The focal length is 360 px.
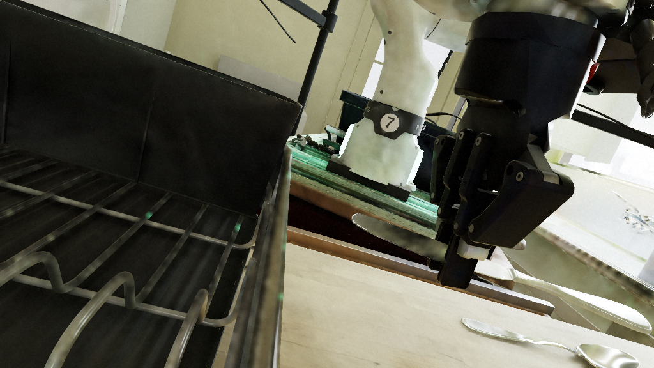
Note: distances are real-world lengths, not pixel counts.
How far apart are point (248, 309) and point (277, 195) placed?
0.168 ft

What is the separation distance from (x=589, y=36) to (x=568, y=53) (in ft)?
0.047

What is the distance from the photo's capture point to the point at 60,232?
0.202 metres

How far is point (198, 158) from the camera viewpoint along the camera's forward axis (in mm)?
279

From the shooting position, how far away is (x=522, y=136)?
0.654 feet

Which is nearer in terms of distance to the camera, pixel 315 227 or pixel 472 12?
pixel 472 12

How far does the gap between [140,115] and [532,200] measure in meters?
0.264

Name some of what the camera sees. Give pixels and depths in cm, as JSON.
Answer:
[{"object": "silver utensil", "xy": [626, 314], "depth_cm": 27.2}, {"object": "metal dish rack", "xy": [262, 313], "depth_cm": 8.1}, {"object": "silver spoon", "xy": [619, 360], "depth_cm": 39.3}]

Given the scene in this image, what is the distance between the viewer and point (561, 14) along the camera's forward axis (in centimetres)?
19.2

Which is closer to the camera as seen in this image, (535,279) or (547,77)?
(547,77)

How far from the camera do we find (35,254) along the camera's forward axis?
0.130 m

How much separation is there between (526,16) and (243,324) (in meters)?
0.206

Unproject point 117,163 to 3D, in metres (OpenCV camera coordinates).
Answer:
(-0.162, -0.016, 0.278)

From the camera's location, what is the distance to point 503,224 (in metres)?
0.203

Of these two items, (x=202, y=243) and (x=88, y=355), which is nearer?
(x=88, y=355)

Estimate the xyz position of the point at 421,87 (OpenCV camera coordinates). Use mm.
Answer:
(173, -176, 654)

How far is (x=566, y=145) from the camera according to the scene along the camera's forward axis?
6.009 feet

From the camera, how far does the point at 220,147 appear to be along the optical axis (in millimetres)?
277
